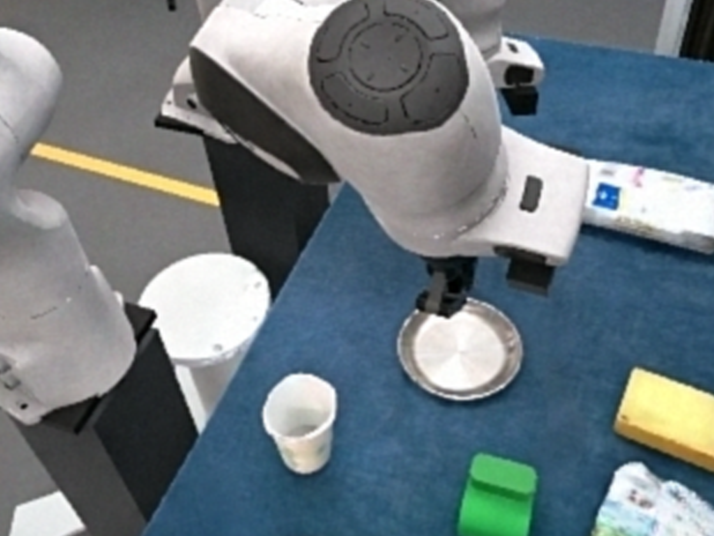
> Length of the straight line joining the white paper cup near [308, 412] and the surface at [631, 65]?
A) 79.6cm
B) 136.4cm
A) 79.6cm
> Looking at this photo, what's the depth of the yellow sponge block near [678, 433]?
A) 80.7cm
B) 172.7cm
A) 80.7cm
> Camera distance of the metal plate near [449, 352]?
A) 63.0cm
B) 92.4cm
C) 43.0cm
B) 92.4cm
